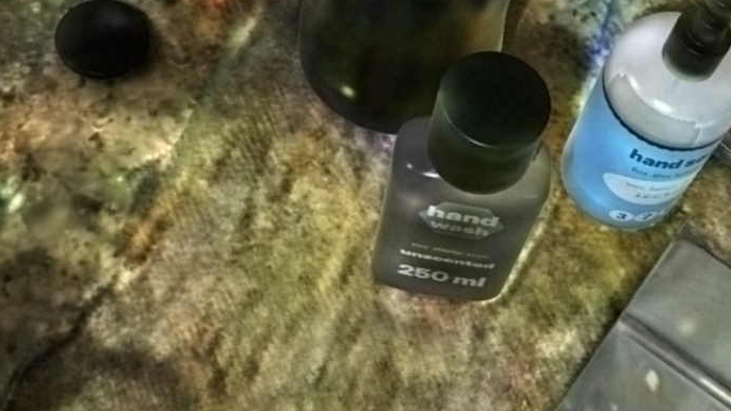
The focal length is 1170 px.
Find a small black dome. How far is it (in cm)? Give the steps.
Pixel: (83, 30)
Opposite edges: (54, 39), (151, 39)
Size in the image = 151 − 54 = 97 px
Real size ≈ 4.9 cm
Distance from the camera = focal length × real size ÷ size in the image = 1170 × 4.9 ÷ 97 = 59.1 cm
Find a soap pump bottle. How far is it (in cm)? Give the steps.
Pixel: (635, 120)
Opposite edges: (591, 90), (709, 156)
Size in the image = √((709 − 591)² + (156 − 90)²) = 135 px
Real size ≈ 6.5 cm
Distance from the camera = focal length × real size ÷ size in the image = 1170 × 6.5 ÷ 135 = 56.3 cm
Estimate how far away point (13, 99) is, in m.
0.602
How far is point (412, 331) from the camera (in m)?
0.578
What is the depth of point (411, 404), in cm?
56.1
